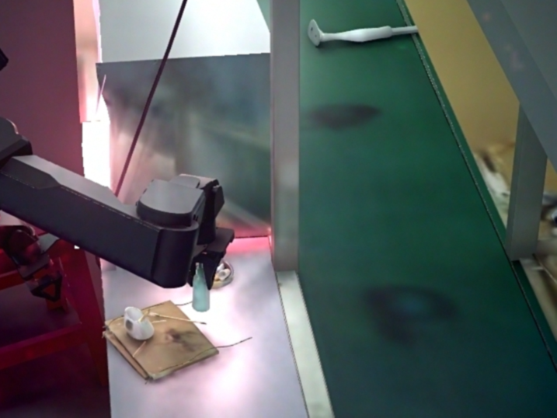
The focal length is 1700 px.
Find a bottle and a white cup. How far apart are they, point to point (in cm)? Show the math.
Bottle: at (198, 299), depth ≈ 278.8 cm
White cup: at (135, 325), depth ≈ 278.5 cm
Difference in the image plane ≈ 11.1 cm
Depth difference = 278.8 - 278.5 = 0.3 cm
Total distance = √(difference in the image plane² + depth difference²) = √(11.1² + 0.3²) = 11.1 cm
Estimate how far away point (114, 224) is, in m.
2.38
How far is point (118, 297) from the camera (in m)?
2.93
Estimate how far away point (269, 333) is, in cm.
282.4
